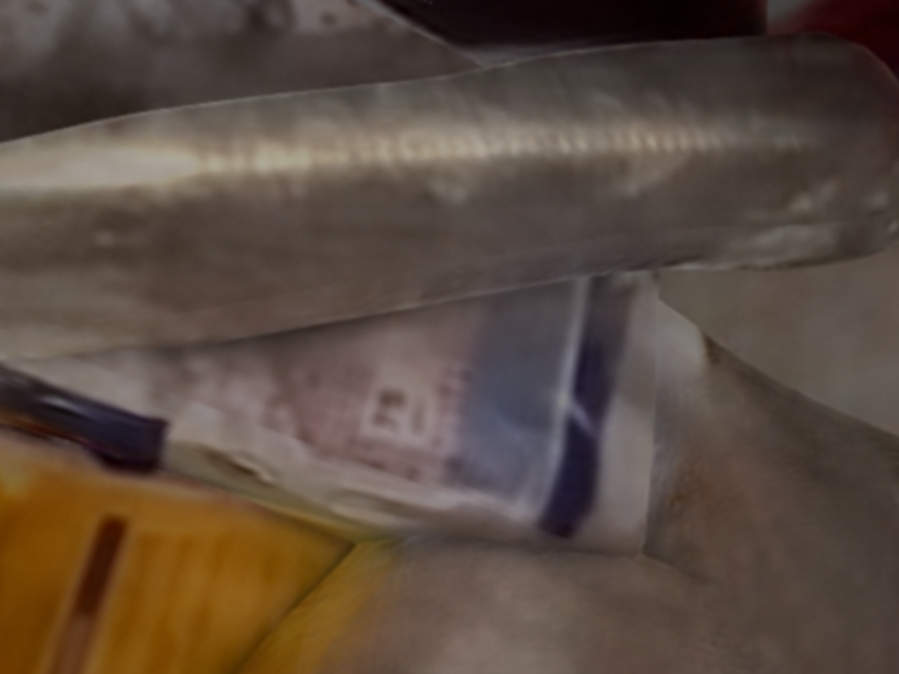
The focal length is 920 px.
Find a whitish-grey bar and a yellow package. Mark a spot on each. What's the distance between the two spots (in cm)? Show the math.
Whitish-grey bar: pixel (537, 155), depth ≈ 31.7 cm
Yellow package: pixel (37, 544), depth ≈ 32.4 cm
Offset in the image plane ≈ 22.3 cm
Depth offset = 32.4 - 31.7 = 0.7 cm
Distance = √(offset in the image plane² + depth offset²) = √(22.3² + 0.7²) = 22.3 cm
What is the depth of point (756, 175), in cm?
34.6
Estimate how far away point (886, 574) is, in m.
0.316
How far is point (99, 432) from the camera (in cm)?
34.1
